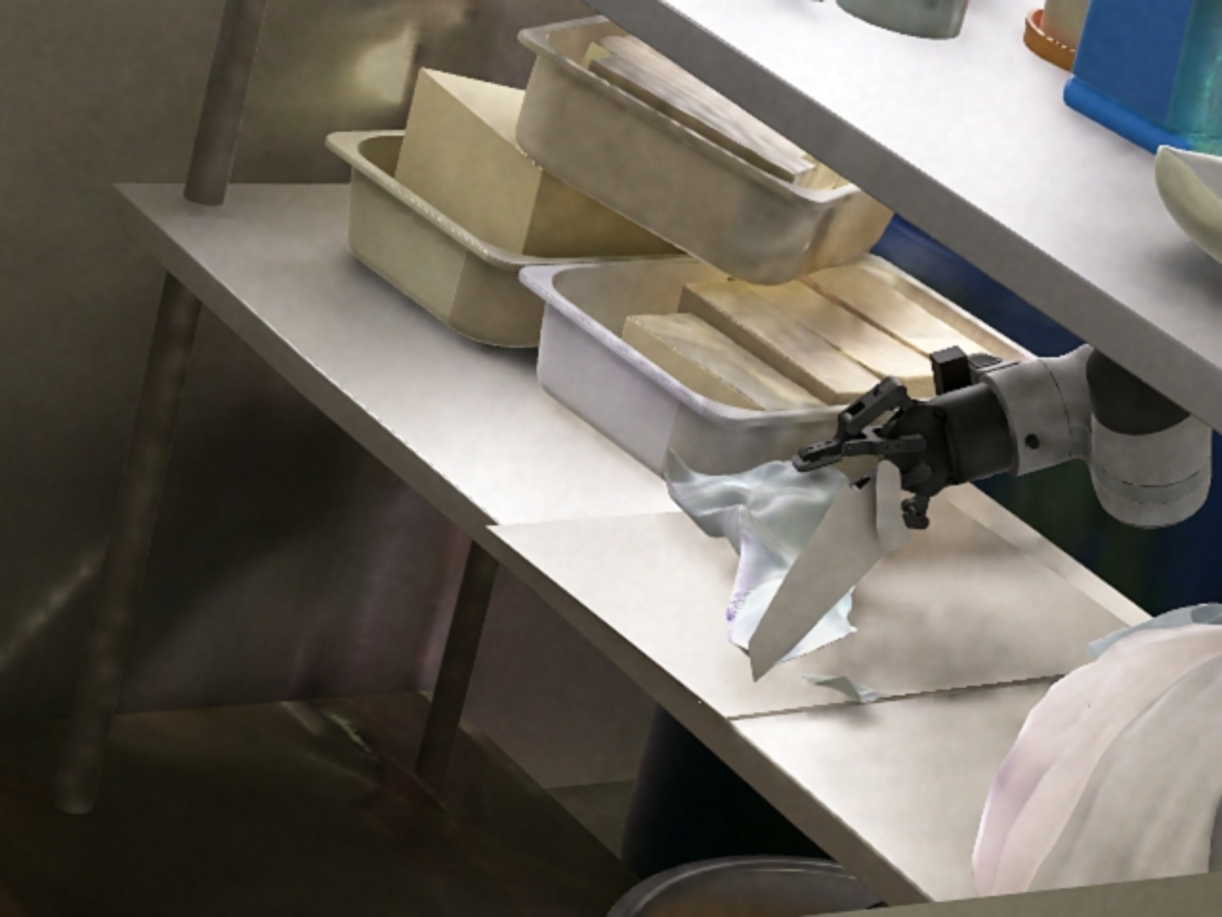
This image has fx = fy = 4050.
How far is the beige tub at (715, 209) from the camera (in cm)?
364.2
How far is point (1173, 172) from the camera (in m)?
2.711
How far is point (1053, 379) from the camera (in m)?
3.300
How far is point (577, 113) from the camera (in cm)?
351.3
